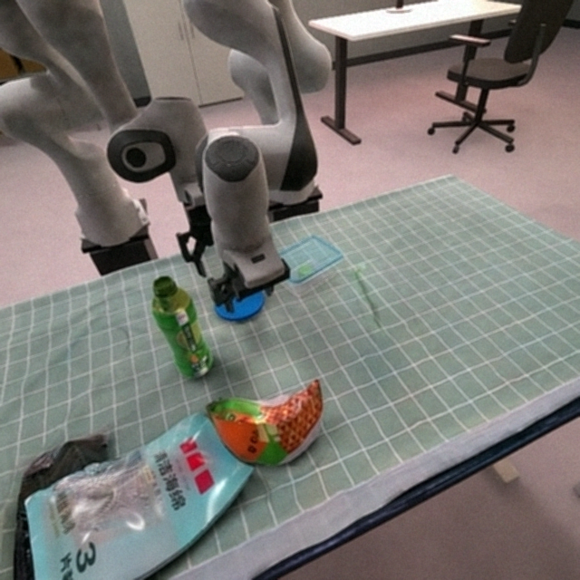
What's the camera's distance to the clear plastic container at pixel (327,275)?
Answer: 848 millimetres.
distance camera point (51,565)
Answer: 458 millimetres.
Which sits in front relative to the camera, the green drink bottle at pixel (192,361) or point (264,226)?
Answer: Point (264,226).
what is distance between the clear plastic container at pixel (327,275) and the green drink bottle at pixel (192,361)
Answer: 348 millimetres.
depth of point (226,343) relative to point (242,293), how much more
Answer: 168 millimetres.
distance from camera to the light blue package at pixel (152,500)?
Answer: 521 millimetres.
